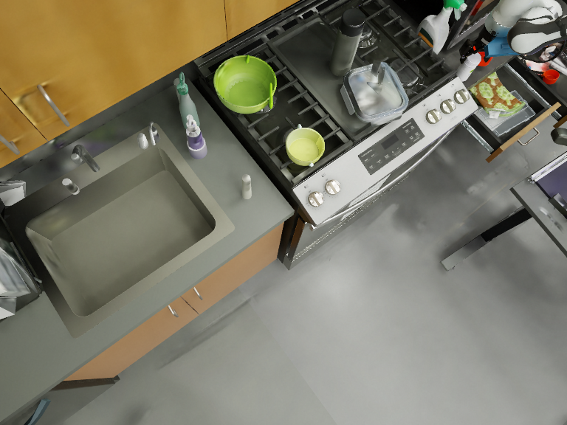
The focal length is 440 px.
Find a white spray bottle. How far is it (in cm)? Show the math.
Position in the image: (430, 30)
Endpoints: (425, 42), (449, 16)
Apparent size = sqrt((449 - 425)**2 + (42 - 16)**2) = 35 px
Real size ~ 12.4 cm
Distance = focal length * real size / apparent size = 440 * 12.4 / 35 = 155.9 cm
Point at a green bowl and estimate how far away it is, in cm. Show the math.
Position in the image: (238, 76)
Endpoints: (214, 84), (276, 84)
Apparent size = 276 - 214 = 62 px
Real size ~ 19.9 cm
Distance = focal length * real size / apparent size = 440 * 19.9 / 62 = 141.2 cm
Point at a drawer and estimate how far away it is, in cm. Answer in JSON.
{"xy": [492, 139], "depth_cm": 167.3}
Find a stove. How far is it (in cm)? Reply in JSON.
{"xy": [289, 175], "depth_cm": 138.3}
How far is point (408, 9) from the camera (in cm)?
170.1
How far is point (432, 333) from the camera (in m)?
2.172
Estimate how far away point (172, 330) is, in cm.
192.5
